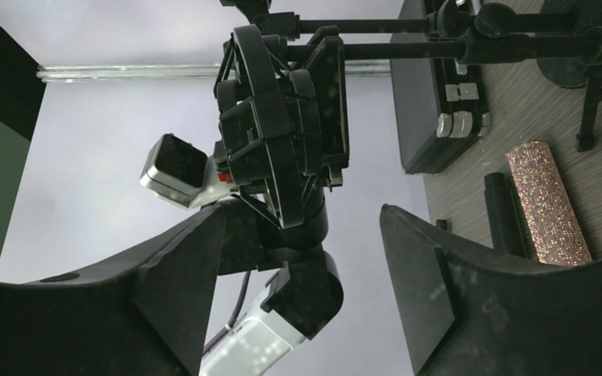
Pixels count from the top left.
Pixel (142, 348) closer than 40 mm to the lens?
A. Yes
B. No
B
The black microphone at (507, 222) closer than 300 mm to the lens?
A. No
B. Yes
A
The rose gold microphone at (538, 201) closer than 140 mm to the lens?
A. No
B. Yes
A
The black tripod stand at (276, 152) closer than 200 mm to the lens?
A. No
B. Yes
B
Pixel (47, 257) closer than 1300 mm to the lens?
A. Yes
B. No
A
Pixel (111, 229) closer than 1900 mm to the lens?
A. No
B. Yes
B
